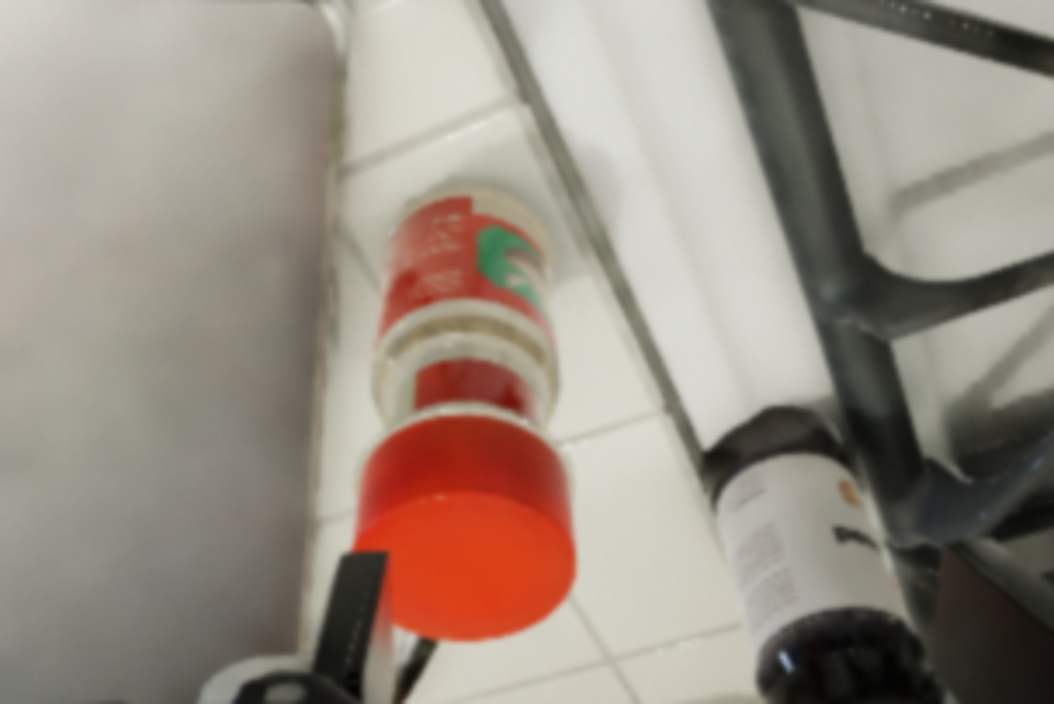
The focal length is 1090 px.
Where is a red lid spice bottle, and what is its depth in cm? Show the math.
Pixel: (480, 289)
Edge pixels: (374, 339), (557, 342)
Span in the image = √((557 − 374)² + (342 − 339)²) = 183 px
True span ≈ 4.2 cm
Distance = focal length × true span ÷ span in the image = 1090 × 4.2 ÷ 183 = 25.0 cm
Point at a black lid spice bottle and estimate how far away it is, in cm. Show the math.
Pixel: (823, 553)
Edge pixels: (728, 564), (872, 527)
Span in the image = √((872 − 728)² + (564 − 527)²) = 149 px
True span ≈ 4.1 cm
Distance = focal length × true span ÷ span in the image = 1090 × 4.1 ÷ 149 = 30.0 cm
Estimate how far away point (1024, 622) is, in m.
0.13
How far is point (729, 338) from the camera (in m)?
0.32
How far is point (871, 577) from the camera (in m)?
0.29
